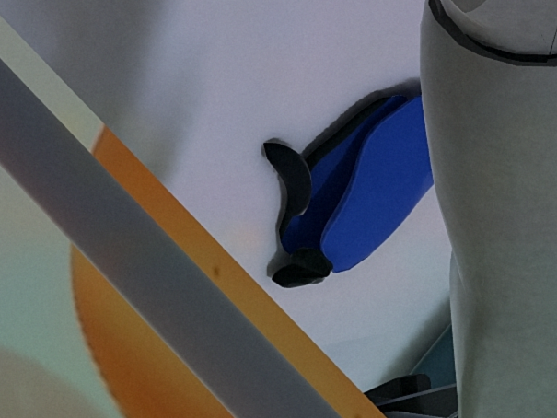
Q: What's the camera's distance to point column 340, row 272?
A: 7.6 ft, roughly.
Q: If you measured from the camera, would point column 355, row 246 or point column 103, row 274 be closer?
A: Point column 103, row 274 is closer to the camera.
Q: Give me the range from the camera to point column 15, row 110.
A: Somewhere near 4.7 ft.
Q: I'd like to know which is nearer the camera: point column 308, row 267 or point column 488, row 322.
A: The nearer one is point column 488, row 322.
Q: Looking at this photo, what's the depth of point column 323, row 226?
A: Somewhere near 7.5 ft.
